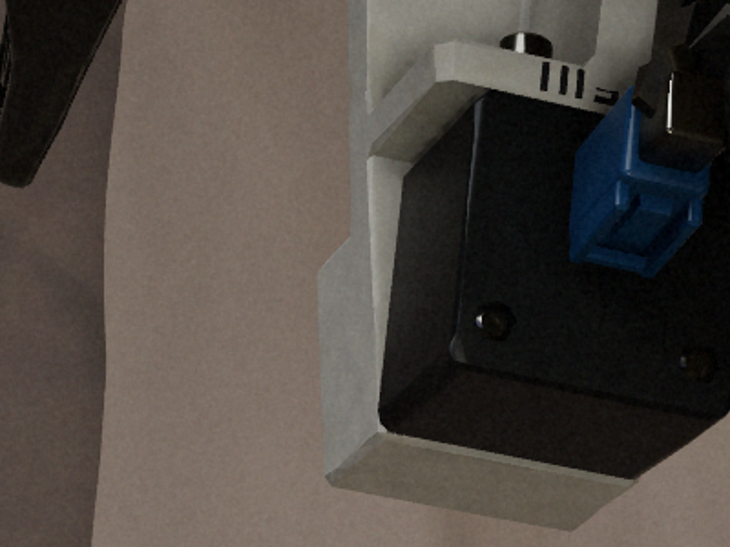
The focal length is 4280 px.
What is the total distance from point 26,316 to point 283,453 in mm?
67

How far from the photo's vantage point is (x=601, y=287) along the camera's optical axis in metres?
0.418

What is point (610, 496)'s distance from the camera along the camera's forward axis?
444 millimetres

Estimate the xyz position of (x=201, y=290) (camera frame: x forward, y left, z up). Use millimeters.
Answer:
(718, 27, -3)

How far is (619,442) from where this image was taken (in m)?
0.427

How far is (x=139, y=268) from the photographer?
73.0cm

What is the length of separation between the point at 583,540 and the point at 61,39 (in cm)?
19.9

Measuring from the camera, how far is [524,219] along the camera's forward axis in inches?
16.46

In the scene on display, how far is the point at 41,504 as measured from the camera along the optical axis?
0.707 meters

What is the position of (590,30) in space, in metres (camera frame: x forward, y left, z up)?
(0.429, -0.023, 0.024)

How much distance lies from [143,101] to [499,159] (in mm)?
340

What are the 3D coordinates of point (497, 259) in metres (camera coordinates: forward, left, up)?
(0.416, -0.013, 0.001)

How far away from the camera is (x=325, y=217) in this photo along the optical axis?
71.8 cm

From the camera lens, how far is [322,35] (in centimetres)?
75.4

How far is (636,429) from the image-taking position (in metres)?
0.423

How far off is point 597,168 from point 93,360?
321 mm
